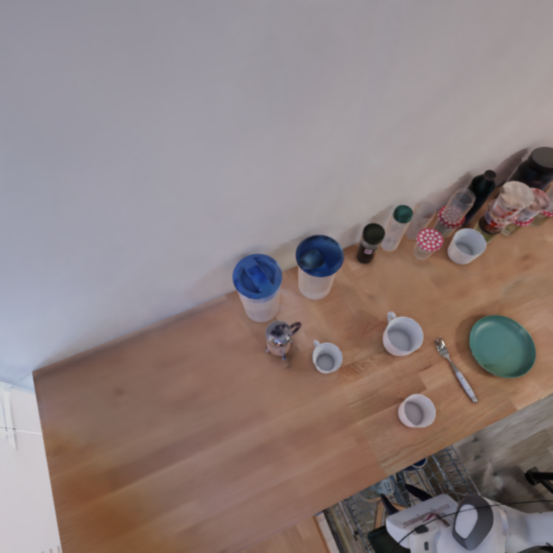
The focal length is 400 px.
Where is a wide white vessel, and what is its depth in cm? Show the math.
Position in the image: (396, 333)
Opposite edges: (384, 331), (423, 339)
Apparent size = sqrt((423 - 384)^2 + (339 - 331)^2) = 40 px
Actual size ≈ 10.9 cm
Distance = focal length * actual size / apparent size = 400 * 10.9 / 40 = 109.0 cm
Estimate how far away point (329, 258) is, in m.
1.082
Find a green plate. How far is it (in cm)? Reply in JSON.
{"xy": [492, 350], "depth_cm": 118.1}
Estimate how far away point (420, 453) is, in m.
1.069
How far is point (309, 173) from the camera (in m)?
0.904
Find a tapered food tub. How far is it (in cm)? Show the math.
Position in the image: (515, 196)
Opposite edges: (502, 185), (519, 211)
Apparent size = sqrt((519 - 502)^2 + (211 - 185)^2) = 31 px
Actual size ≈ 8.9 cm
Distance = focal length * actual size / apparent size = 400 * 8.9 / 31 = 114.8 cm
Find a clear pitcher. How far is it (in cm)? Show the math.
Position in the image: (312, 271)
Opposite edges: (298, 267), (340, 267)
Apparent size = 340 - 298 = 42 px
Actual size ≈ 11.9 cm
Distance = focal length * actual size / apparent size = 400 * 11.9 / 42 = 113.3 cm
